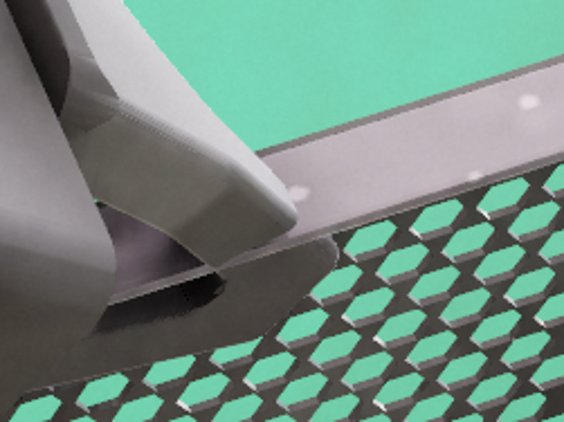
### What is the true 3D distance from pixel column 407, row 43 to pixel column 526, row 384 in centimetres?
19.9 cm

### Camera distance of pixel column 219, row 59 in centimetres?
78.7 cm

### Would you say pixel column 290, row 75 sits under 100 cm away from the camera?
yes

### How much further from the lens than pixel column 180, row 90 is pixel column 526, row 384 in centimetres?
8.2 cm

### i need the depth for pixel column 450, row 158
(in centimetres)
54.2 cm

